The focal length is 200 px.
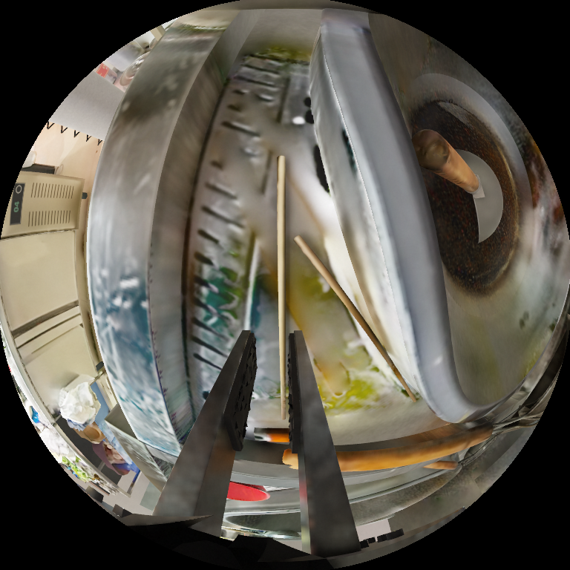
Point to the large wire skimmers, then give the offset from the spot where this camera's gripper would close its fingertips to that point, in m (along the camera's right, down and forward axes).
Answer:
(398,455), offset (0.141, 0.168, 0.049)

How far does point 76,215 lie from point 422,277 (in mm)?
1578

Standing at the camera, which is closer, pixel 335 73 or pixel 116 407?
pixel 335 73

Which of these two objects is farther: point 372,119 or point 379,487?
point 379,487

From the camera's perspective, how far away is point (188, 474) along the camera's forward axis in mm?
25

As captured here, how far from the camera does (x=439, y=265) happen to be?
9.0 centimetres

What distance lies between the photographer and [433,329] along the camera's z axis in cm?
10.0

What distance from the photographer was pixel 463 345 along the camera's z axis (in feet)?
0.636

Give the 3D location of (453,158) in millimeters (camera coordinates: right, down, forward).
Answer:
(124, -93, 86)

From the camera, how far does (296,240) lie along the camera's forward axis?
145 mm

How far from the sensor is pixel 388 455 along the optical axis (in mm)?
150

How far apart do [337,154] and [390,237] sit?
63mm

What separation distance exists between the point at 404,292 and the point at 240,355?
87 mm

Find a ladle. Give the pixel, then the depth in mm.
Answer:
[450, 168], 93 mm

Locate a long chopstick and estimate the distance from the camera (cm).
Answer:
[364,325], 16.3 cm

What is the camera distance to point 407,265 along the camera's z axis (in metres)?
0.090

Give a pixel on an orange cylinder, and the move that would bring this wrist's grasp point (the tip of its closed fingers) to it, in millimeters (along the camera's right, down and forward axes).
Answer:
(283, 436), offset (5, 155, 102)

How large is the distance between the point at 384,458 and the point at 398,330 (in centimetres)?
18.1

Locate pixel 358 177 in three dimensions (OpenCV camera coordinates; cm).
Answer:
(3.9, -5.7, 9.0)

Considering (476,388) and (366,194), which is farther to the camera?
(476,388)

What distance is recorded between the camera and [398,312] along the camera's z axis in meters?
0.099
